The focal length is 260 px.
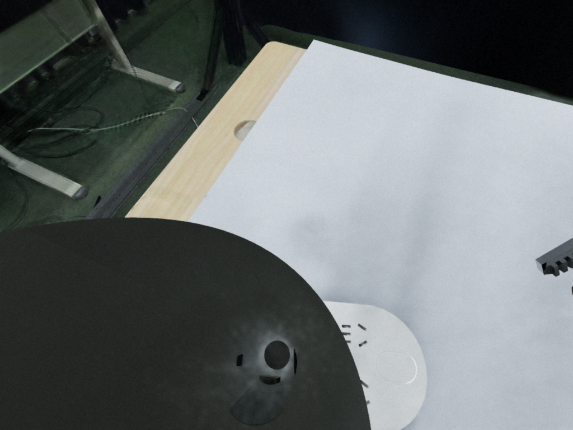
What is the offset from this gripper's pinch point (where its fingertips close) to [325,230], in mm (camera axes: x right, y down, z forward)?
(57, -26, 229)

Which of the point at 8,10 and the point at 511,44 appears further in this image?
the point at 8,10

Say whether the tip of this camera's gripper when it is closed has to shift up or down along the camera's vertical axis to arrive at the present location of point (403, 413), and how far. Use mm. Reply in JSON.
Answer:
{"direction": "down", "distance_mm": 112}

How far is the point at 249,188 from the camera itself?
14.60 inches

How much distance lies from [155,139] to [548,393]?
4.604 ft

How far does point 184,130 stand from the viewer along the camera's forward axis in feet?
4.175

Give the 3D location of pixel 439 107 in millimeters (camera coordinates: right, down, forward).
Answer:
(255, -180, 439)

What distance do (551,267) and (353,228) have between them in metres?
0.214

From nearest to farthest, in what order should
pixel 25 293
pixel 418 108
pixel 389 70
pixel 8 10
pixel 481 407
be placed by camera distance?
pixel 25 293
pixel 481 407
pixel 418 108
pixel 389 70
pixel 8 10

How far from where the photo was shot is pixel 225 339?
2.66 inches

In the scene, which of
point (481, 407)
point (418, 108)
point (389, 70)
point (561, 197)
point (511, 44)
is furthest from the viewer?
point (511, 44)

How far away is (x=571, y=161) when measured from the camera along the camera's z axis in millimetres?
384

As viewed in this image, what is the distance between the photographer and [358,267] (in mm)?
319

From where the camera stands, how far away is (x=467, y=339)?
28.3cm

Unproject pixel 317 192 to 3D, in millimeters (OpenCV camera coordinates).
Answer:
(43, -32, 368)

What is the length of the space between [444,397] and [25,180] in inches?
63.45

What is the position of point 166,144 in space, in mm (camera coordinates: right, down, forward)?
(-553, -323, 1211)

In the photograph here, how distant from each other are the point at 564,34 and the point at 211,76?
1.383m

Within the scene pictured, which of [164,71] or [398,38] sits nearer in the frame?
[398,38]

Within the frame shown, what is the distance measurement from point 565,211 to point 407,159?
20.9cm

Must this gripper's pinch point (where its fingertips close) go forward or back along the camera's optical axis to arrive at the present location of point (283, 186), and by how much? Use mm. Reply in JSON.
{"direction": "forward", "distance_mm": 260}

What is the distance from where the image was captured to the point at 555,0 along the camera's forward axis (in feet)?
2.694

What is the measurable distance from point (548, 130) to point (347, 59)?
13.70 inches

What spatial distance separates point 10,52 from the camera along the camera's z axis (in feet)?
3.357

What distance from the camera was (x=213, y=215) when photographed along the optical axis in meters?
0.352

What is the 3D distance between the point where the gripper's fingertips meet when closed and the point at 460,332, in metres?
0.274
